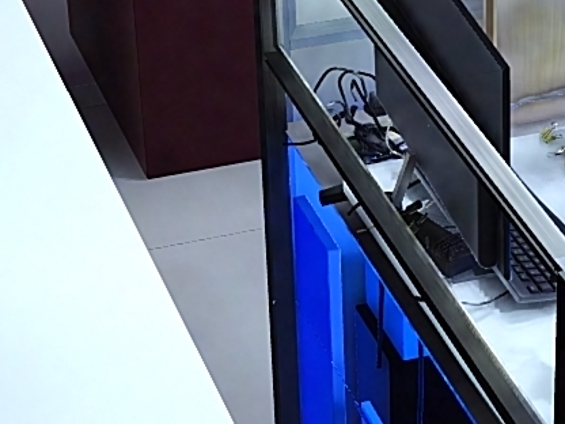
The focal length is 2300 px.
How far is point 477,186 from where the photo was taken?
2970 mm

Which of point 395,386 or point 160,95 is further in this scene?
point 160,95

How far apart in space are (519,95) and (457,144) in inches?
36.89

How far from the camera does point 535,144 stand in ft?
11.44

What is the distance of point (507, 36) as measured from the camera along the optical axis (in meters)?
3.59

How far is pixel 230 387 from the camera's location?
4388mm

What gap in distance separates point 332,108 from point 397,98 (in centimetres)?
41.7

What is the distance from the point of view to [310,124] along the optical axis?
341.4 centimetres

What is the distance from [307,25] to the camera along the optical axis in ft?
11.94

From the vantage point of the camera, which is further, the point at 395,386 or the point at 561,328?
the point at 395,386

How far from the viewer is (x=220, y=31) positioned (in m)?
4.98

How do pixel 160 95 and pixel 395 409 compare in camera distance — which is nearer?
pixel 395 409

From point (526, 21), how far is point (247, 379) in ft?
3.68

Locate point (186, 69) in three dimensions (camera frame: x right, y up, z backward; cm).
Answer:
(-20.7, 30.8, -500.4)

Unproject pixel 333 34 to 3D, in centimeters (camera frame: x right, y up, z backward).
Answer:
(8.1, 28.1, -364.6)

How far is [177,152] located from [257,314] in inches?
24.31

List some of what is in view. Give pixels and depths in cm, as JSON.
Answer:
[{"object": "blue panel", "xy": [314, 292], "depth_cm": 371.2}]

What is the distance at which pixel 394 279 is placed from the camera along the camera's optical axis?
3281 millimetres
